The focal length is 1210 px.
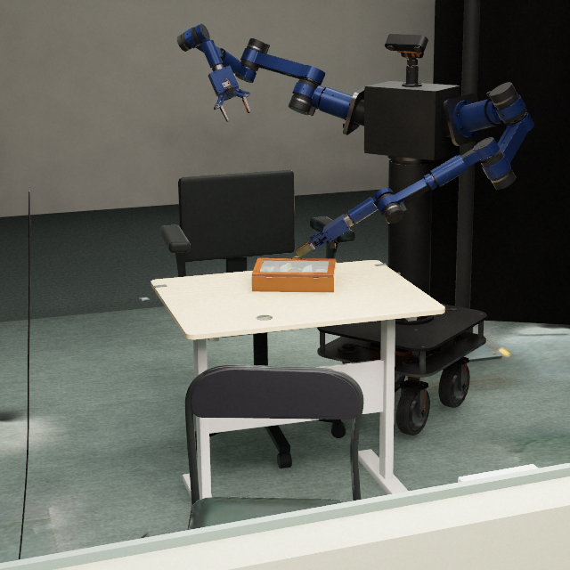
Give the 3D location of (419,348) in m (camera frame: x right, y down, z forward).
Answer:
(0.470, 0.222, 4.200)

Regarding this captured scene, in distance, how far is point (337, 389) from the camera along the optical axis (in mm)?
2889

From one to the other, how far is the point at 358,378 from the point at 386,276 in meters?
0.357

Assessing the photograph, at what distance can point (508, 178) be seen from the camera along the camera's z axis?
3.825 meters

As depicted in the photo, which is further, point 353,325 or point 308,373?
point 353,325

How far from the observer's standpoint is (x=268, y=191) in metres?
4.457

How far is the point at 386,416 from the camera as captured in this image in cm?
394.3

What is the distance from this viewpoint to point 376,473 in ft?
13.295

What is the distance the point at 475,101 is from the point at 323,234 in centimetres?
78.1

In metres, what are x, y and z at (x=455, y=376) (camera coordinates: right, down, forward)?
(0.651, 0.348, 4.602)

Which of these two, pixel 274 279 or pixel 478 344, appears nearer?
pixel 274 279

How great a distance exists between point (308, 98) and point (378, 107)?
11.80 inches

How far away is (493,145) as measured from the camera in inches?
149.24

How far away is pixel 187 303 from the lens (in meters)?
3.724

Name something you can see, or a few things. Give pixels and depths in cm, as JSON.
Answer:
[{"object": "brown wooden compartment box", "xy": [300, 273], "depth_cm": 381.0}, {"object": "office chair", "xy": [214, 230], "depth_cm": 443.4}, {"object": "folding chair", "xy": [298, 402], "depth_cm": 290.2}]

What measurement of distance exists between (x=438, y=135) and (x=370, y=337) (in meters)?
0.753

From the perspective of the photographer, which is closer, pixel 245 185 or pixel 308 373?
pixel 308 373

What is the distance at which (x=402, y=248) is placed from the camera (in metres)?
4.395
